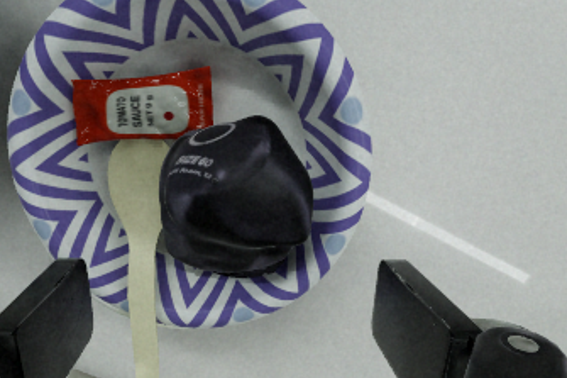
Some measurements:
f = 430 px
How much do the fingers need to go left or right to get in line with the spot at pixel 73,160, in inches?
2.9 inches left

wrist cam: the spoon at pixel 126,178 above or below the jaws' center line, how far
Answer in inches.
0.5 inches up

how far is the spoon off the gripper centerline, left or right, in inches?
2.0 inches left

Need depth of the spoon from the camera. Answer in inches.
8.4 inches

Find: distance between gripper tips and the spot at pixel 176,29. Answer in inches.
4.7 inches

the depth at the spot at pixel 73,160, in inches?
8.1 inches

